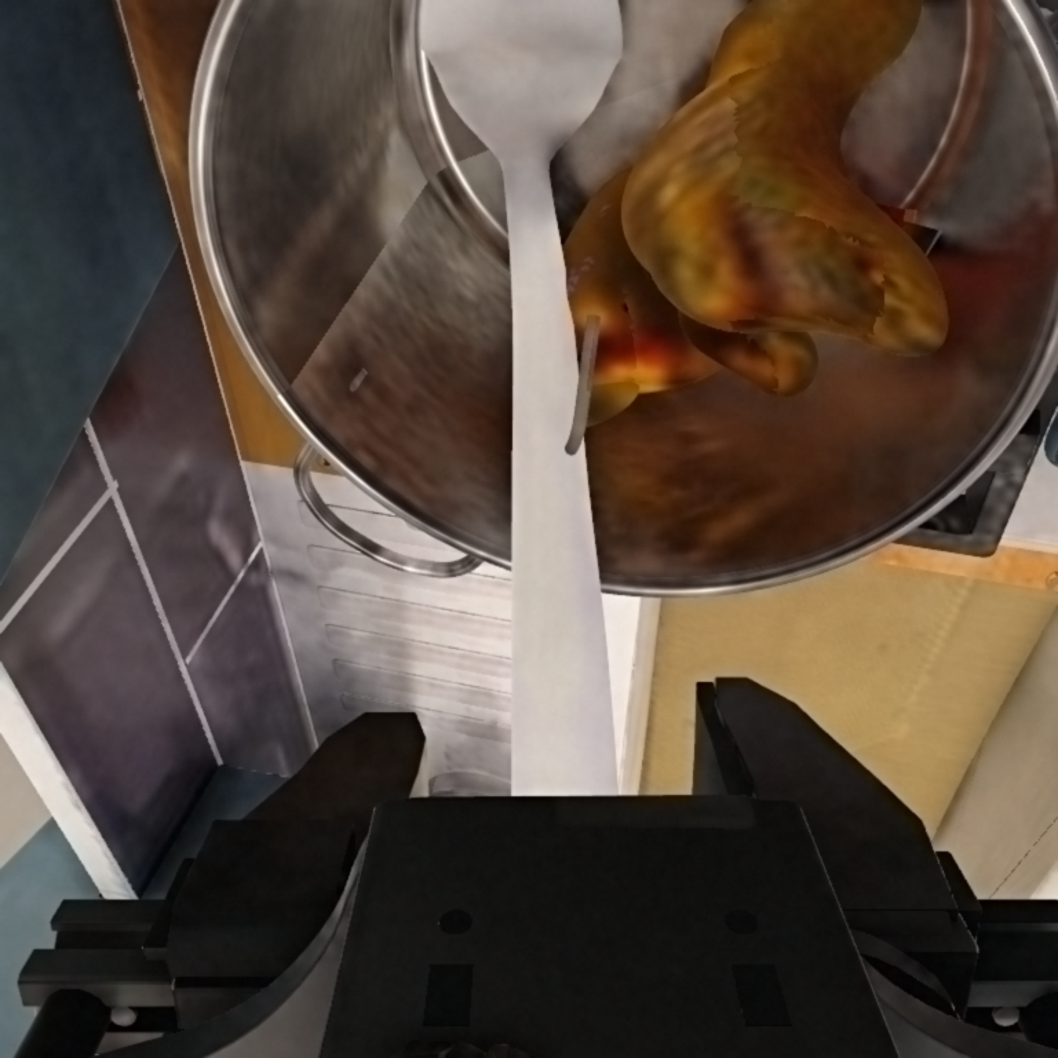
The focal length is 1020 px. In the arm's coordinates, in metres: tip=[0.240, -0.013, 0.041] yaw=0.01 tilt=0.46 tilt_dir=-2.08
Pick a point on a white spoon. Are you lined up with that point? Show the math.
White spoon: at (526, 91)
Going straight down, the gripper lands at: (670, 324)
Gap right in the image ≈ -0.022 m
Gap up in the image ≈ 0.058 m
Image right, in the arm's axes = (cos(yaw), sin(yaw)) = (cos(0.01), sin(0.01)) = (1.000, 0.010)
Image up, in the arm's axes = (-sin(yaw), cos(yaw)) = (-0.010, 1.000)
Move = gap right * image right + gap up * image up = -0.022 * (1.000, 0.010) + 0.058 * (-0.010, 1.000) = (-0.023, 0.058) m
Goal = tip + move = (0.240, -0.013) + (-0.023, 0.058) = (0.217, 0.045) m
Length of the move = sqrt((-0.023)^2 + 0.058^2) = 0.062 m
Lined up (within 0.02 m)? 0.062 >= 0.02, so no
